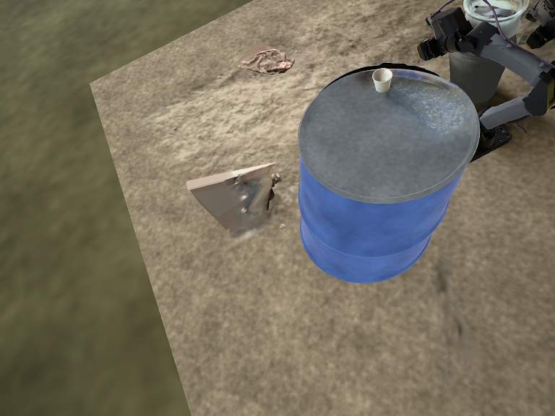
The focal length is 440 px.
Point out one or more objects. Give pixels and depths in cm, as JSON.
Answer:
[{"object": "brown rag", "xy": [274, 60], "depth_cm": 205.2}, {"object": "blue drum", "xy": [342, 251], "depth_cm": 127.7}, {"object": "white container", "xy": [381, 76], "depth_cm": 119.2}]

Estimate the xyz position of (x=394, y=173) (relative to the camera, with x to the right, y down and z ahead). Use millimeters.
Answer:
(279, -82, 1048)

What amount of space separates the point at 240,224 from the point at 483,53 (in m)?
0.967

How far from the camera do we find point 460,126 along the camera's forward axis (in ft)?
3.530

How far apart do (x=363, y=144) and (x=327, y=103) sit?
18.2cm

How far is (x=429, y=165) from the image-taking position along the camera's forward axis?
1.038 metres

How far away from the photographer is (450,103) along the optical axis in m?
1.120

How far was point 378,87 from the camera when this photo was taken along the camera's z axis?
46.26 inches

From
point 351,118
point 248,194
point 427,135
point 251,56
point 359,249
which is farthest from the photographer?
point 251,56

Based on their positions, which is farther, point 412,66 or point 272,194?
point 272,194

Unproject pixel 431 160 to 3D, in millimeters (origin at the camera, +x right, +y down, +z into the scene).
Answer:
(367, -113, 1044)

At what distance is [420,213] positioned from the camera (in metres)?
1.079

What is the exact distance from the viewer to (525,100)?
4.115 feet

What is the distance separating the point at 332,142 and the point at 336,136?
0.92 inches

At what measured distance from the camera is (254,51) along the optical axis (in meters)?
2.140

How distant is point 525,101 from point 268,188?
862 millimetres

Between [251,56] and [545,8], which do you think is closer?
[545,8]

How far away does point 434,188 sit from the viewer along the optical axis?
3.256ft
